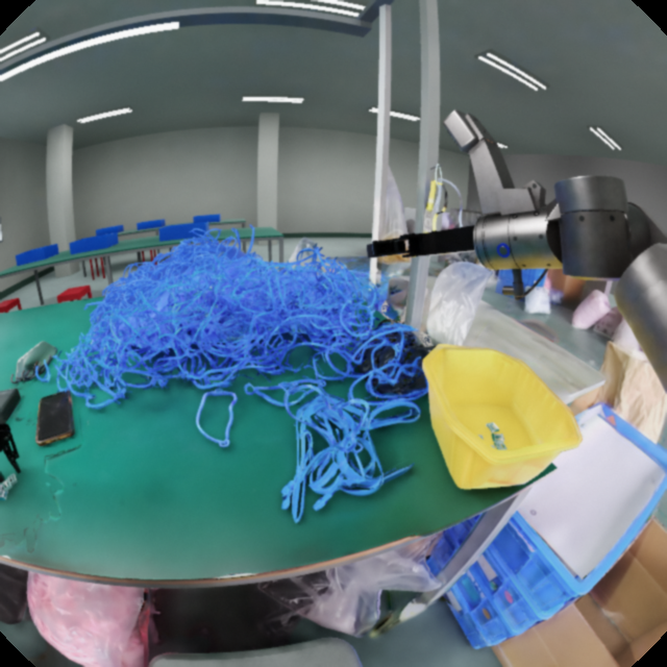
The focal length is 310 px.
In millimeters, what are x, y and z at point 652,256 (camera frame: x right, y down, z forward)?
(206, -49, 117)

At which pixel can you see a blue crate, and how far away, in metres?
[494,613], 0.459 metres

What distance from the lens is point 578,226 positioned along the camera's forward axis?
171 millimetres

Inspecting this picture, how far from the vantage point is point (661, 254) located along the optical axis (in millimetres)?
113

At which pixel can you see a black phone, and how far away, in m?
[58,411], 0.407 m

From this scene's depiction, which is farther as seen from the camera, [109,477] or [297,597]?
[297,597]

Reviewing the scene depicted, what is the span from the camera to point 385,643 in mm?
564

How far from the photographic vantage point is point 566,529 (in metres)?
0.42

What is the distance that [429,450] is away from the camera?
42.6 centimetres

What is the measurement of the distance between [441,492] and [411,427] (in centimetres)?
13.6

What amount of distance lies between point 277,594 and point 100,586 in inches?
18.81

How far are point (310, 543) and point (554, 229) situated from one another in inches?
15.43

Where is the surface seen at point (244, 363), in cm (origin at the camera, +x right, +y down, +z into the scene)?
(-16.6, 5.5, 55.7)

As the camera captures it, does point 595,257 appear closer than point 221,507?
Yes

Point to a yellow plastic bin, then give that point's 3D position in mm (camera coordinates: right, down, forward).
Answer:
(484, 381), at (270, 87, 502)

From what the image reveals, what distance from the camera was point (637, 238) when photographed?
14.6 centimetres

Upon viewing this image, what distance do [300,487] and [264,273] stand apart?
1.373 ft

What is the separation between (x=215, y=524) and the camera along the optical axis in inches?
11.62

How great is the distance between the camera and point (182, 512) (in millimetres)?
303

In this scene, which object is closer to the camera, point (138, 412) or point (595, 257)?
point (595, 257)

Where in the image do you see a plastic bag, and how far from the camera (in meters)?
(467, 290), 0.701 meters
